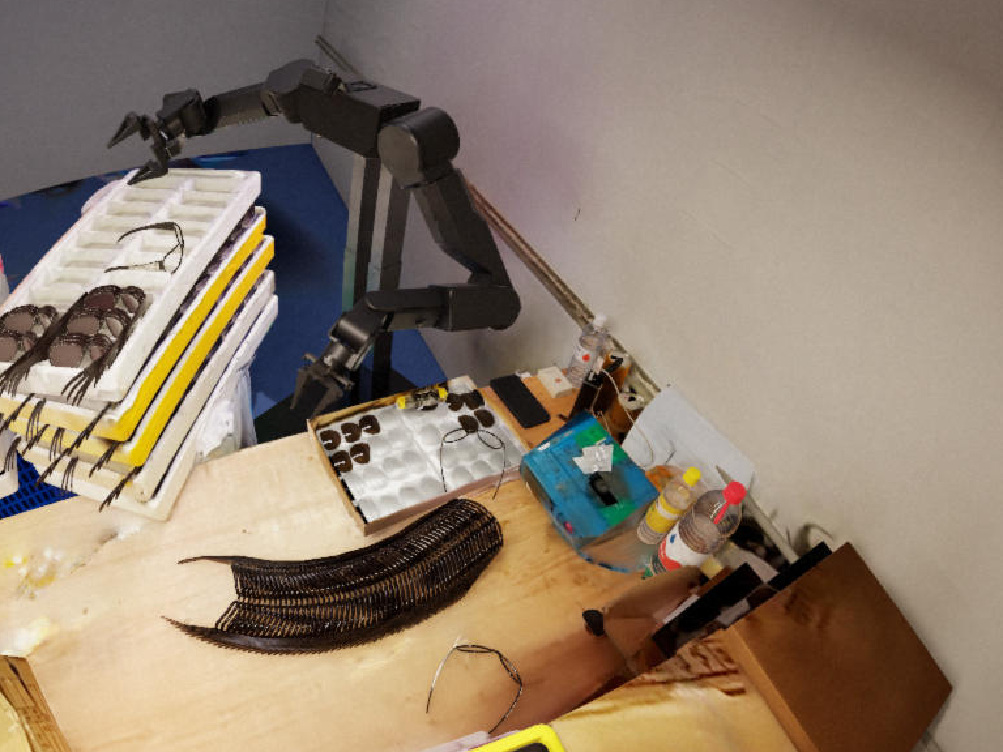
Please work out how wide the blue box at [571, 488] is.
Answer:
20.9 centimeters
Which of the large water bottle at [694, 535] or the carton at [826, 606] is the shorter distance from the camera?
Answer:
the carton
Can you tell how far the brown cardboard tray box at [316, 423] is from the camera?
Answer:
115.1 centimeters
